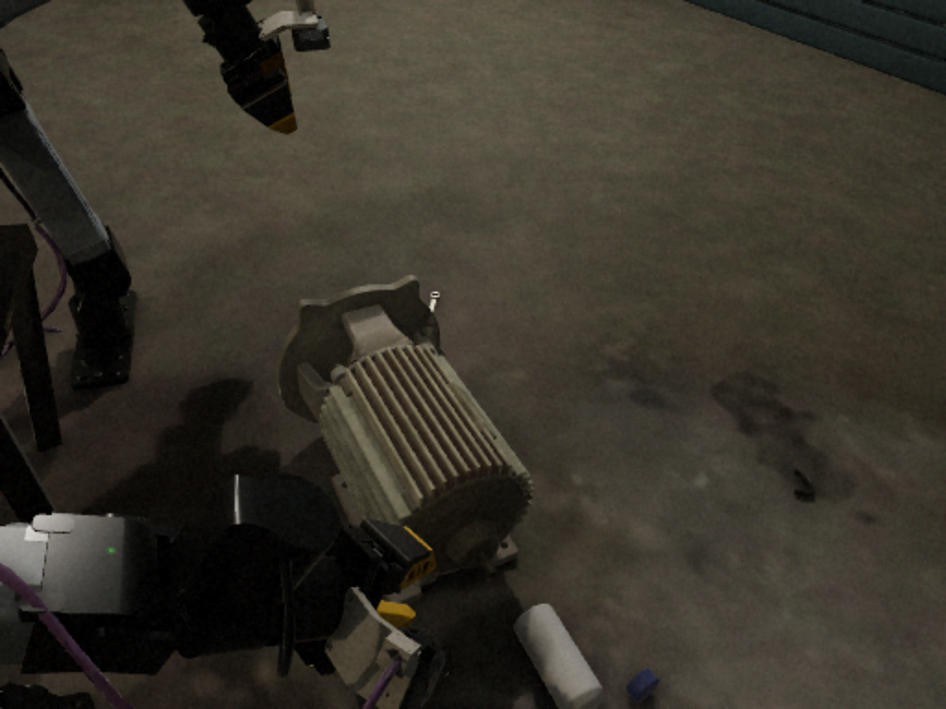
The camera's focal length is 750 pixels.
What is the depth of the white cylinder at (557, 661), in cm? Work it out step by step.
Real size ≈ 4.3 cm
Endpoints: (538, 673), (578, 649)
Apparent size = √((578 − 538)² + (673 − 649)²) = 47 px
Depth = focal length × real size / apparent size = 750 × 4.3 / 47 = 68.6 cm
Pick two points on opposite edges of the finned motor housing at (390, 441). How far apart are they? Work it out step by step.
Real size ≈ 15.0 cm
Endpoints: (339, 468), (472, 398)
Apparent size = √((472 − 339)² + (468 − 398)²) = 150 px
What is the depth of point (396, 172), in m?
1.472
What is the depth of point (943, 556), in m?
0.844
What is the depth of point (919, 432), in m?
0.996
